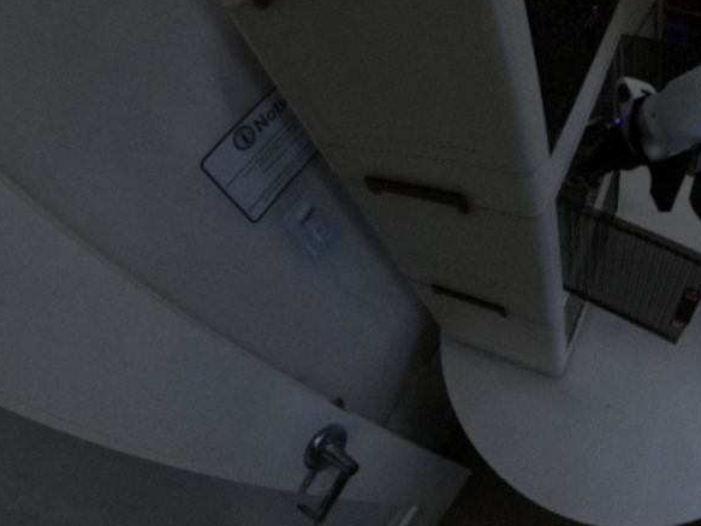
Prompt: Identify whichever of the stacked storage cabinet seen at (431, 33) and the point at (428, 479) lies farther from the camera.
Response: The point at (428, 479)

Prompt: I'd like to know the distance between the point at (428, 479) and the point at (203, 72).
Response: Approx. 1.101 m

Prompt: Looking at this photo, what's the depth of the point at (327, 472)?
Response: Approx. 0.693 m

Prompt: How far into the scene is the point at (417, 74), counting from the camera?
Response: Approx. 0.321 m

